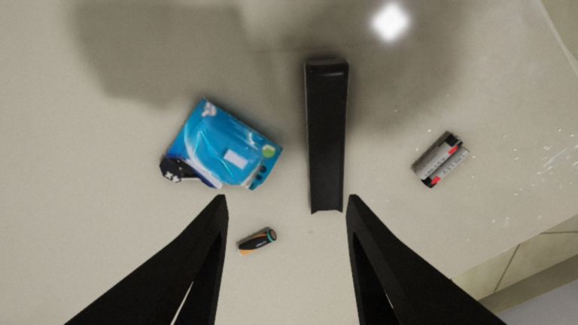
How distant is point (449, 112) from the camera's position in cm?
27.0

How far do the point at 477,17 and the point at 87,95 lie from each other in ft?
1.06

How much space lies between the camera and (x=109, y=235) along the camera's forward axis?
0.35 metres

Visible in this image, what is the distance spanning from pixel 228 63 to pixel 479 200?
0.29m

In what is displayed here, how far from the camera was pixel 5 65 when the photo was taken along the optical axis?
0.25 metres

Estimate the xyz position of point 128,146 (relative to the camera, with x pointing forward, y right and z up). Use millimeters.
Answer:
(289, -154, 15)

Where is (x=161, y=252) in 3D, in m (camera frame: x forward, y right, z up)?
(0.084, -0.035, -0.025)

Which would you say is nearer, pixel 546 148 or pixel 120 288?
pixel 120 288

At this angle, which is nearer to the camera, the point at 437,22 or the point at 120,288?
the point at 120,288

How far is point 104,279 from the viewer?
0.40m

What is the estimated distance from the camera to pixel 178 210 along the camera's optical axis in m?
0.33

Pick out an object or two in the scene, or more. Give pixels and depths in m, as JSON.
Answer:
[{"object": "blue packet", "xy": [253, 156], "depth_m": 0.275}, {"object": "black battery cover", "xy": [319, 95], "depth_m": 0.243}, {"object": "gray battery", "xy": [445, 145], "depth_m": 0.276}]

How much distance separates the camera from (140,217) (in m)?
0.34

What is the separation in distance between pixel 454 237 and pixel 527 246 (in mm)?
1613

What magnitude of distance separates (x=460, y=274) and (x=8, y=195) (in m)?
1.94

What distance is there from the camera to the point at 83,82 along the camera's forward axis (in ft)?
0.83

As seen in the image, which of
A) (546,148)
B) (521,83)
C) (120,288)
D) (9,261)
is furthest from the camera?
(9,261)

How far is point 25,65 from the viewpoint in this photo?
247 millimetres
